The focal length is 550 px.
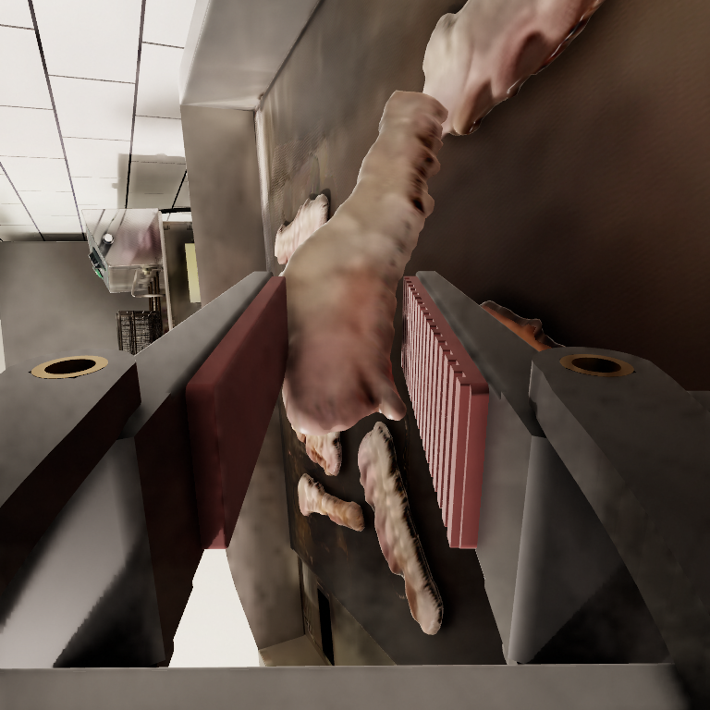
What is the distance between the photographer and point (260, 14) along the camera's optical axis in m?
0.42

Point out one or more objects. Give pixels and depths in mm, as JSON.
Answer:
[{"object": "bacon strip", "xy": [385, 228], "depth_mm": 160}, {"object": "wire fry basket", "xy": [121, 342], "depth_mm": 952}]

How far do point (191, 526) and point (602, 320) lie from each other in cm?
18.0

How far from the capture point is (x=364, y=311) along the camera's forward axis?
0.441 ft

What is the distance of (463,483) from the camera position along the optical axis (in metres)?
0.06

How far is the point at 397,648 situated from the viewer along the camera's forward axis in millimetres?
386

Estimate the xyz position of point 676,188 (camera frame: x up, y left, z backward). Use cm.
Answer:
(5.2, -10.0, -17.0)

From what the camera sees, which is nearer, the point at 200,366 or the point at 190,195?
the point at 200,366

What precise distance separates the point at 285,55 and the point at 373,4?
179 mm

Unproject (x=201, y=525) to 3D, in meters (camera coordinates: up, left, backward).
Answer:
(-0.020, 0.018, -0.064)

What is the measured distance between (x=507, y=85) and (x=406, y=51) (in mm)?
107

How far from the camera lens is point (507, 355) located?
0.07 meters

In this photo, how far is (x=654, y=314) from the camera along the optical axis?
0.18 meters

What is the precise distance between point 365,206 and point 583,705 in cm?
15.8

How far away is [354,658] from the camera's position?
49.2 centimetres

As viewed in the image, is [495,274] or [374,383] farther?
[495,274]

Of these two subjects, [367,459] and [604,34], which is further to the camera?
[367,459]

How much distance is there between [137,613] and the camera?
0.05m
